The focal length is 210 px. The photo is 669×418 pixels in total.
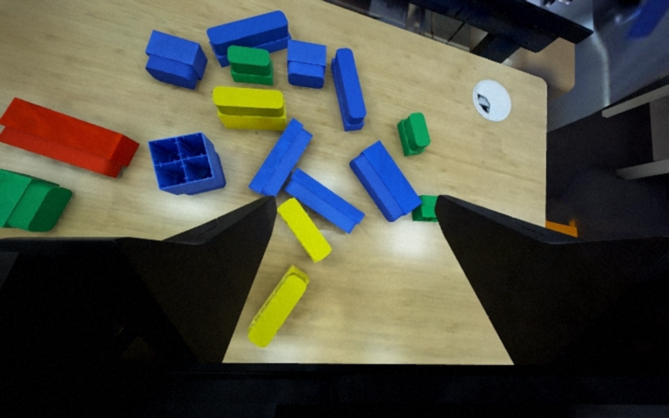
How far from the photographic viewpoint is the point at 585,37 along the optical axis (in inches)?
18.43

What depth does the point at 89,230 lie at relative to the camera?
281 millimetres

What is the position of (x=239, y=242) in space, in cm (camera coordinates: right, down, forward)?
(-3.6, 1.2, 7.7)

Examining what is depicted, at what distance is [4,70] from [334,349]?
618 millimetres

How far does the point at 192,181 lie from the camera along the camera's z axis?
0.886 feet

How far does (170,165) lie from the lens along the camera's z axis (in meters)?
0.261

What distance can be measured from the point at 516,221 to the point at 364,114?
0.305 meters

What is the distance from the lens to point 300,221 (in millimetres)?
276

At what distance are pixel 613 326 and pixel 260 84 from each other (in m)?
0.428

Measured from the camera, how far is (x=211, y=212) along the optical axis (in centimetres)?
31.2

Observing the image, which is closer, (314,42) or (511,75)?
(314,42)

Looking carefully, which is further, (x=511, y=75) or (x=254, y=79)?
(x=511, y=75)

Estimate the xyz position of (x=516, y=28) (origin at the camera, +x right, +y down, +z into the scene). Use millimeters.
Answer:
(450, -448, 510)

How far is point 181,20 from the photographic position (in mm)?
338

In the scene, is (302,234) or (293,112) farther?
(293,112)

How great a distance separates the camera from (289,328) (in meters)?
0.312

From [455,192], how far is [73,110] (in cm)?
62.3
